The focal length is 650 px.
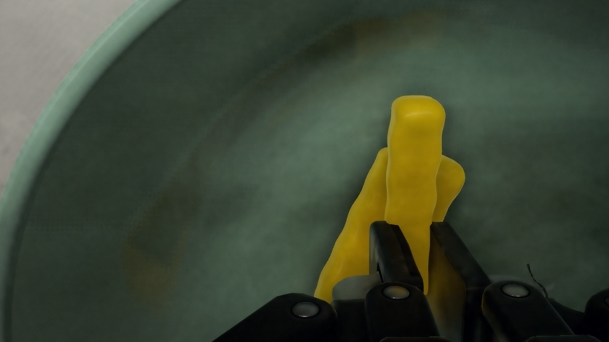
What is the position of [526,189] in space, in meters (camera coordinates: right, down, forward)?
(0.064, 0.005, 0.186)

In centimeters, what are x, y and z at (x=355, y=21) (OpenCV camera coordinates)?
(1.2, -3.5, 15.3)

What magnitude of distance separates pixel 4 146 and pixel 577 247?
167mm

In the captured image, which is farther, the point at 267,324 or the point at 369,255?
the point at 369,255

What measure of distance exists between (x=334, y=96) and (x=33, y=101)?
8.6 centimetres

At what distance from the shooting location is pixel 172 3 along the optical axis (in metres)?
0.094

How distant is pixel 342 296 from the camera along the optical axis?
0.134 meters

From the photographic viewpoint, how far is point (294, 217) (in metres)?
0.190

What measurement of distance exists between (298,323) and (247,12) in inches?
2.32

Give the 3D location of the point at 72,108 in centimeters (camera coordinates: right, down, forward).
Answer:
(-3.5, -0.9, 9.8)

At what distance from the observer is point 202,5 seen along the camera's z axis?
0.104 metres

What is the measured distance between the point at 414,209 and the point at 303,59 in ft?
0.152

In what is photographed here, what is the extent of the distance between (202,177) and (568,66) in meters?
0.095

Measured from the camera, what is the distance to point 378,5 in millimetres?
148

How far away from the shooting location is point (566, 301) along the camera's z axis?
0.185 m

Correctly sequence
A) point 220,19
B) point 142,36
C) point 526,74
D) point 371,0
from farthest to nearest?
point 526,74 → point 371,0 → point 220,19 → point 142,36

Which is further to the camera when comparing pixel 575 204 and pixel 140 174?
pixel 575 204

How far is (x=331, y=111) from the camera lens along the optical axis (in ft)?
0.586

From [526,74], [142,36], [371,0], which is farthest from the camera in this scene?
[526,74]

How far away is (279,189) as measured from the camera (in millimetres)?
186

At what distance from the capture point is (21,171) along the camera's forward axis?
100 millimetres

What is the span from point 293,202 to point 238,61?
5.6 centimetres

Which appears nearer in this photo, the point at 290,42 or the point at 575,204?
the point at 290,42
